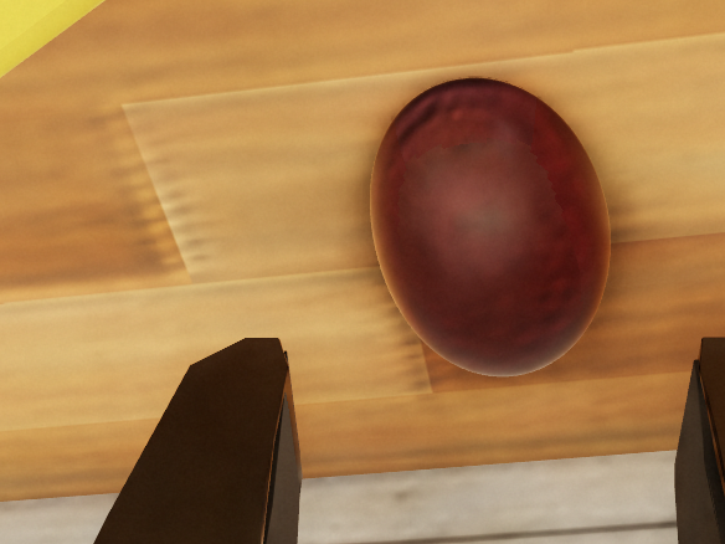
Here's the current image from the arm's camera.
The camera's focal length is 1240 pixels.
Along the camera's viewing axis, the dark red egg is fifteen centimetres out.
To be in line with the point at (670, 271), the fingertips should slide three centimetres right.
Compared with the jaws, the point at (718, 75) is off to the right.
